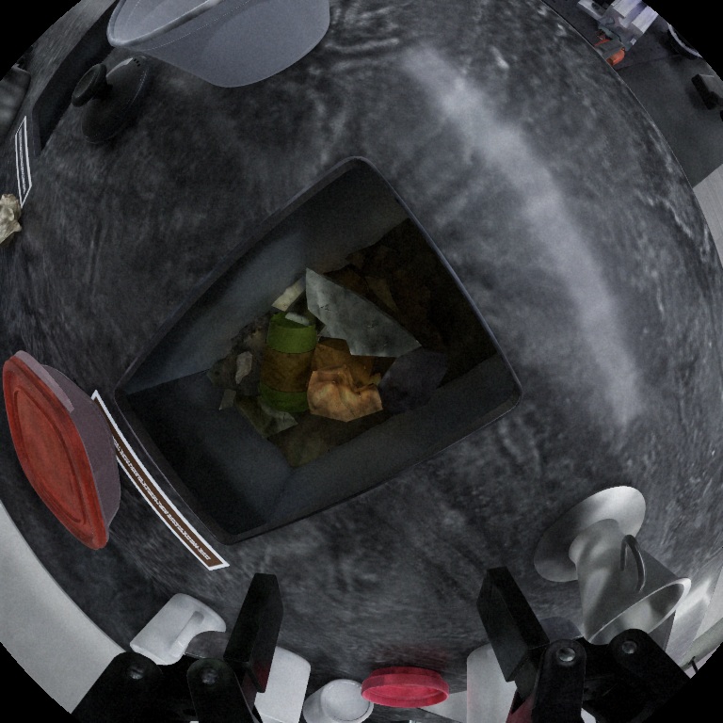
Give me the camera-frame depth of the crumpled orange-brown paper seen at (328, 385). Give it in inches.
13.7 inches
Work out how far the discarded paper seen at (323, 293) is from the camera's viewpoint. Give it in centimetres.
31.3 centimetres
